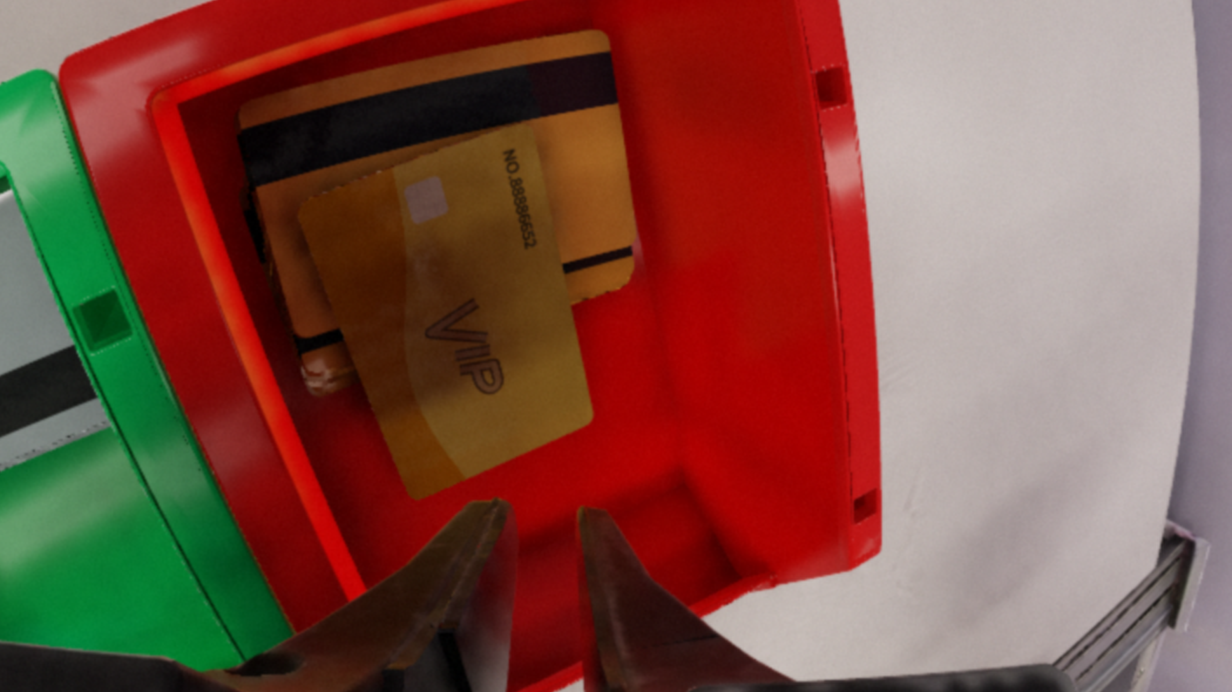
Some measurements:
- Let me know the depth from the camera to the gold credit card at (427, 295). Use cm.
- 18.1 centimeters.
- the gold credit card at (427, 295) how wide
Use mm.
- 54 millimeters.
